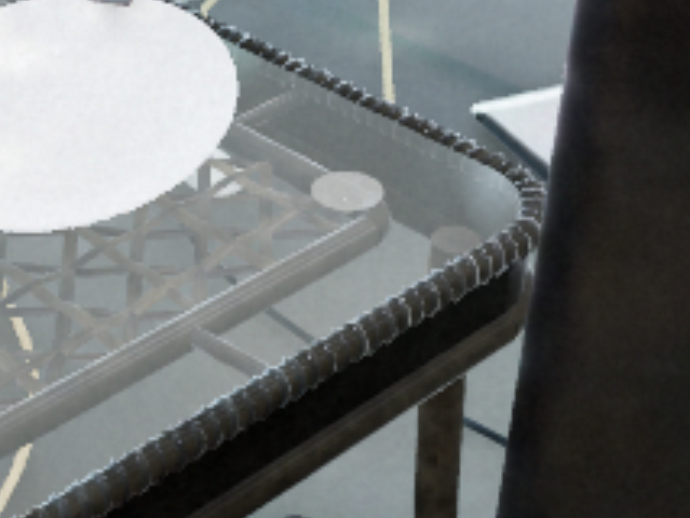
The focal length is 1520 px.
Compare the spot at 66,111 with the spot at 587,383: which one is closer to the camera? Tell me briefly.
Closer: the spot at 587,383
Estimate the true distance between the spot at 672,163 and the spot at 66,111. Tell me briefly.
Just about 37.3 cm.
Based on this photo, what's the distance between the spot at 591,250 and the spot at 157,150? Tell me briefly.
Straight line: 30.8 cm.
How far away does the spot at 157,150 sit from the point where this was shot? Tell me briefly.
Close to 64.0 cm.
